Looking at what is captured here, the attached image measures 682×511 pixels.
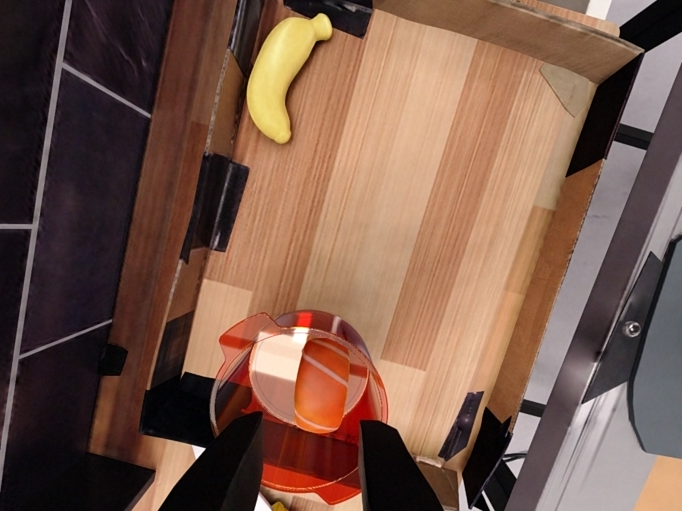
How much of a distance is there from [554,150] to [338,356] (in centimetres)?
16.9

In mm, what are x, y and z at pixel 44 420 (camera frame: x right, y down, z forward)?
(-154, 86, 134)

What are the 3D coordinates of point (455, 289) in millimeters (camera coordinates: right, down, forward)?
(70, 21, 157)

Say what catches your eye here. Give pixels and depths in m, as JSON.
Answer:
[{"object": "yellow toy banana", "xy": [276, 60], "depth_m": 0.126}]

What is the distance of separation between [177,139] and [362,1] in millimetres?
127

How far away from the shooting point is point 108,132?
0.413 feet

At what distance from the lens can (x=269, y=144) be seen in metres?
0.148

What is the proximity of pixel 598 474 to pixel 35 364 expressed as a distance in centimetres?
32.1

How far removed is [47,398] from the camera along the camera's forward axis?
0.132m

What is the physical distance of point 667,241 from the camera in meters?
0.148

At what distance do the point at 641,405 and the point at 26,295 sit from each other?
12.76 inches

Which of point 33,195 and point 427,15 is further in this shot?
point 427,15

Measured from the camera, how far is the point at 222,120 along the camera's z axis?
0.131m

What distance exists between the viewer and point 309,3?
140 millimetres

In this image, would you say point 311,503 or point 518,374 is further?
point 311,503

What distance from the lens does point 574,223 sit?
0.135m

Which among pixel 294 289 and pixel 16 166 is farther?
pixel 294 289

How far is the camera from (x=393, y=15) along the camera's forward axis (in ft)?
0.463
